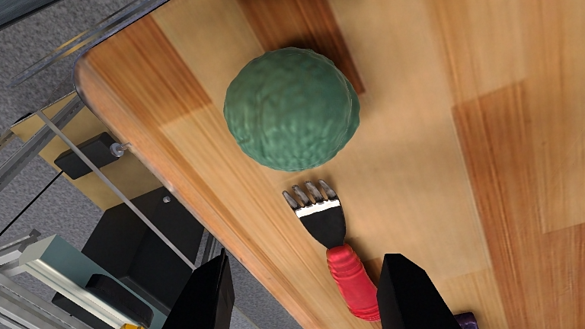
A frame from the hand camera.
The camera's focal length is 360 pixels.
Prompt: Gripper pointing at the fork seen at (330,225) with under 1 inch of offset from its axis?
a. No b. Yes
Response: a

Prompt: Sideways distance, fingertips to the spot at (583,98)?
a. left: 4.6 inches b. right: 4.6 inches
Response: b

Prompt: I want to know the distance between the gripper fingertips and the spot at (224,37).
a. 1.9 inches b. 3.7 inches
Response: b

